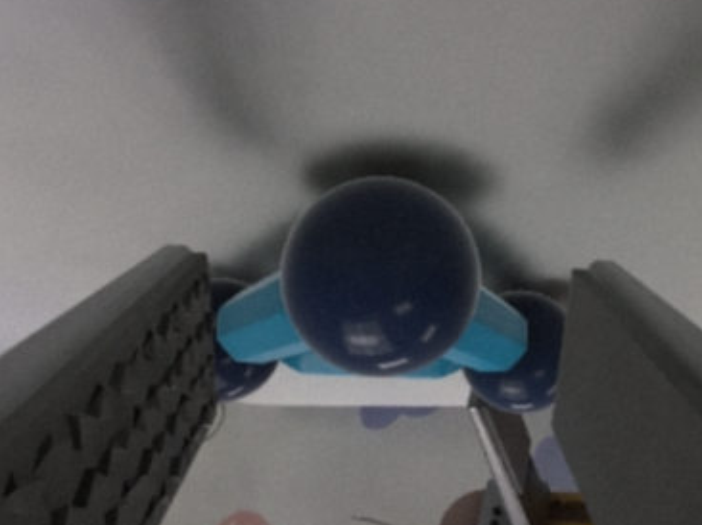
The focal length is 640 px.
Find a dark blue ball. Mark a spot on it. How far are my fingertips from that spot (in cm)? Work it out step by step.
Where the fingertips would meet: pixel (388, 342), depth ≈ 9.0 cm
Dark blue ball: pixel (371, 280), depth ≈ 9.3 cm
Ahead = object depth - fingertip depth = 9.3 - 9.0 = 0.3 cm
Right of the fingertips ≈ -0.3 cm
Down from the fingertips ≈ -0.9 cm
Total distance = √(ahead² + right² + down²) = √(0.3² + (-0.3)² + (-0.9)²) = 1.0 cm
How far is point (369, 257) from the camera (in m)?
0.093
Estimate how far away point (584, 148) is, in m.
0.100
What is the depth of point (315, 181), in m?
0.115
